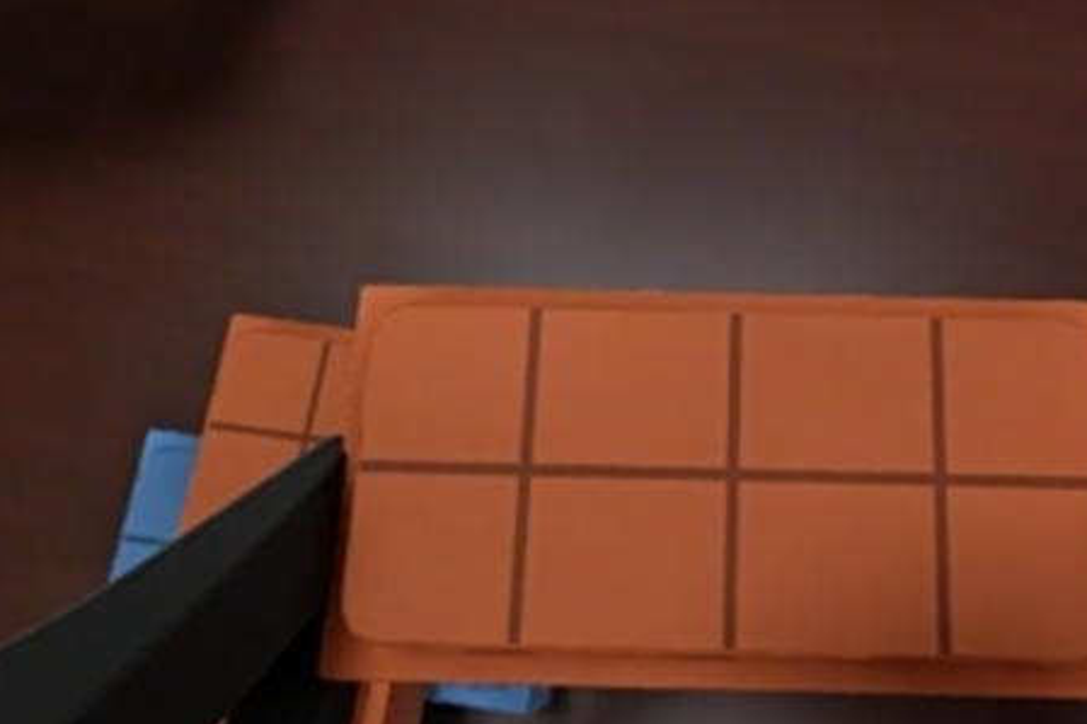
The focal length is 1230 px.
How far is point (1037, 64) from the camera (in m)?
0.217
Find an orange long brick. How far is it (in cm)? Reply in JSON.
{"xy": [807, 533], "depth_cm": 9.4}
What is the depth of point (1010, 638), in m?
0.092
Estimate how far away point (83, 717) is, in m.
0.062
